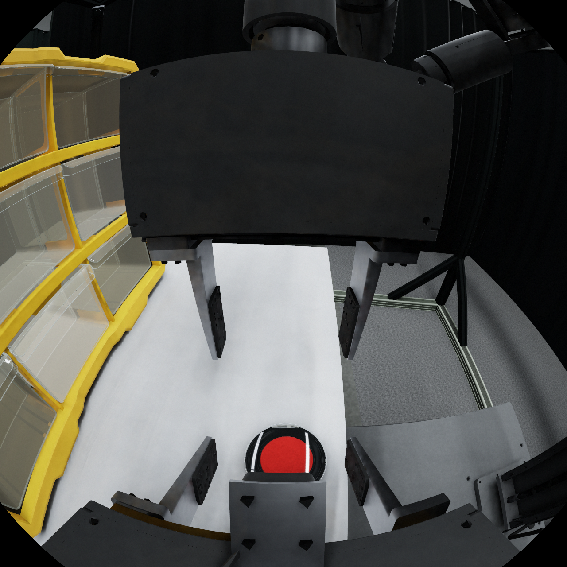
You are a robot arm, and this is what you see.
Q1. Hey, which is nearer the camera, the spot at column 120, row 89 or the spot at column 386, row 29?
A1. Looking at the spot at column 120, row 89 and the spot at column 386, row 29, the camera sits closer to the spot at column 120, row 89.

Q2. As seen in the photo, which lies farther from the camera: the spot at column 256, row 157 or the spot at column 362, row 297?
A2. Of the spot at column 256, row 157 and the spot at column 362, row 297, the one sitting further away is the spot at column 362, row 297.

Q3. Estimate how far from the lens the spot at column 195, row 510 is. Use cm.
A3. From the viewpoint of this photo, the spot at column 195, row 510 is 8.7 cm away.

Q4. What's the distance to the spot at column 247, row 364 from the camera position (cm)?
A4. The distance from the camera to the spot at column 247, row 364 is 23.1 cm.

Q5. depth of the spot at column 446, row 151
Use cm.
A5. Seen from the camera, the spot at column 446, row 151 lies at a depth of 8.7 cm.

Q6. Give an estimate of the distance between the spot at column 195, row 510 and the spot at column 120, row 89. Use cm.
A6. Measured point to point, the spot at column 195, row 510 and the spot at column 120, row 89 are 21.3 cm apart.

